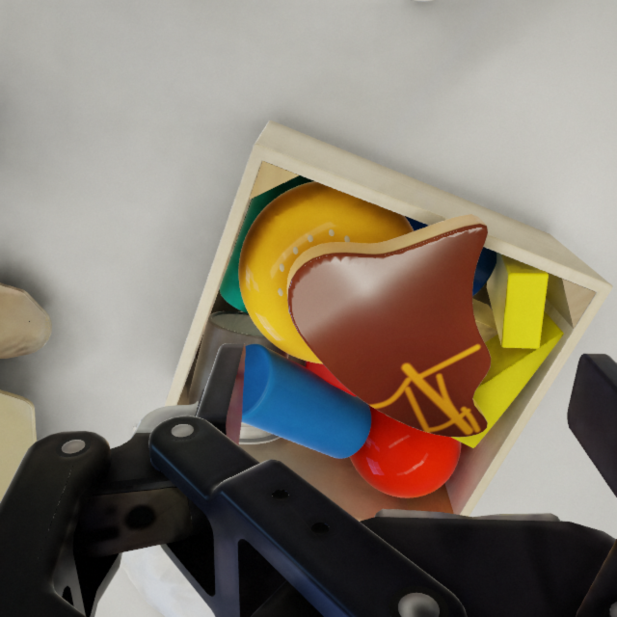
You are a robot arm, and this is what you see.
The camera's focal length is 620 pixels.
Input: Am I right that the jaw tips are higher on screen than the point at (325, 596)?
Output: yes
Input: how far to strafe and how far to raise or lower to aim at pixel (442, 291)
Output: 0.7 inches to the right, 0.2 inches up
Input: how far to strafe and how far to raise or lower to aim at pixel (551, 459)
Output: 3.9 inches to the right, 4.5 inches down
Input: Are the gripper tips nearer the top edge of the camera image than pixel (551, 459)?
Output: yes
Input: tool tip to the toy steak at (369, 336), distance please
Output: 1.3 inches
